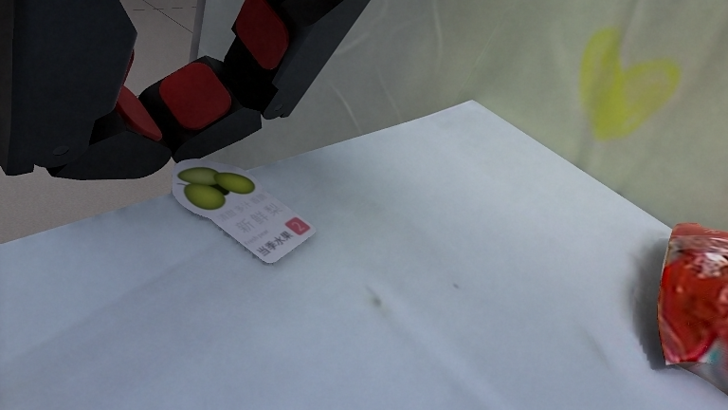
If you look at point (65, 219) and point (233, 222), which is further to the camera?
point (65, 219)

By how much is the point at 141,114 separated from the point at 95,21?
8.5 cm

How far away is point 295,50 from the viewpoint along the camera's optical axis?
0.764 ft

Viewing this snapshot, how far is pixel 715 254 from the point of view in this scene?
10.54 inches

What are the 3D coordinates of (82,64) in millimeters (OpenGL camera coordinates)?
(-94, 47, -156)

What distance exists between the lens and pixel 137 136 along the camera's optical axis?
212mm

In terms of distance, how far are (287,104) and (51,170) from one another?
0.12 meters

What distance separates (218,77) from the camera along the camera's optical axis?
252mm

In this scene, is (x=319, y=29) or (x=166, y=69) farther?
(x=166, y=69)

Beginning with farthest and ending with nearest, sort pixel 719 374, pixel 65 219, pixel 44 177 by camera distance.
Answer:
pixel 44 177 > pixel 65 219 > pixel 719 374

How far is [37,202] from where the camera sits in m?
1.12

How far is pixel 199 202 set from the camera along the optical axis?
0.22m

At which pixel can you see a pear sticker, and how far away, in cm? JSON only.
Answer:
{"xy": [195, 177], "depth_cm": 22.8}

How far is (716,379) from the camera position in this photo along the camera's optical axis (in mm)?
246

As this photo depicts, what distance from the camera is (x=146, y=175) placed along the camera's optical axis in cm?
24.5

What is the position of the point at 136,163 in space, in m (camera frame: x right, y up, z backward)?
(-0.111, 0.020, -0.230)

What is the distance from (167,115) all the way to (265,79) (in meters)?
0.06

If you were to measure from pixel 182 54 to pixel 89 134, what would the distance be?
1.95m
